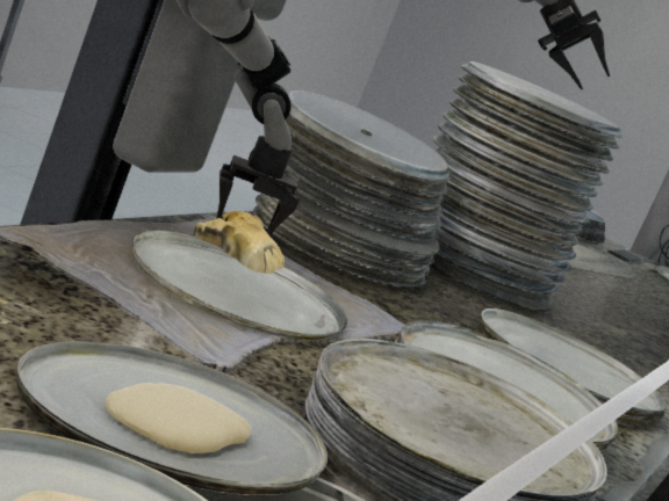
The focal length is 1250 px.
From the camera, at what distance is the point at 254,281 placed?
1.99 meters

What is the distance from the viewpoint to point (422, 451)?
4.555ft

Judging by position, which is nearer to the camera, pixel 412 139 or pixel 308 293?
pixel 308 293

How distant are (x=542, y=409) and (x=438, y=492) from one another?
341 mm

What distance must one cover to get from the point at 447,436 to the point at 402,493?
12.5cm

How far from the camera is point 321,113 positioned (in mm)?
2322

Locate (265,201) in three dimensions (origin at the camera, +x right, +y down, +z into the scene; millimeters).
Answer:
(-131, -93, 2356)

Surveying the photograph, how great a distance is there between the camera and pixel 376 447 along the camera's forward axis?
4.494 ft

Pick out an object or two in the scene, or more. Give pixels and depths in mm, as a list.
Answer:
- empty pan (453, 393): 1607 mm
- pale dough (180, 412): 1300 mm

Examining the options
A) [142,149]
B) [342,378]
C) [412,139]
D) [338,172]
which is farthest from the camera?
[412,139]

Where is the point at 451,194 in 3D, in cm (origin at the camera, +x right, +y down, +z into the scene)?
(23.7, -11.5, 254.6)

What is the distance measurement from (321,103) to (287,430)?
1.09 m

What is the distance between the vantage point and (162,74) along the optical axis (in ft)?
6.32

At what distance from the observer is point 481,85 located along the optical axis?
2532 millimetres

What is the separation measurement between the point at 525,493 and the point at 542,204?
4.034ft

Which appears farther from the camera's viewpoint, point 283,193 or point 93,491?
point 283,193

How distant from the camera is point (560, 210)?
99.49 inches

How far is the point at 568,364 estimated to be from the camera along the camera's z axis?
7.185 ft
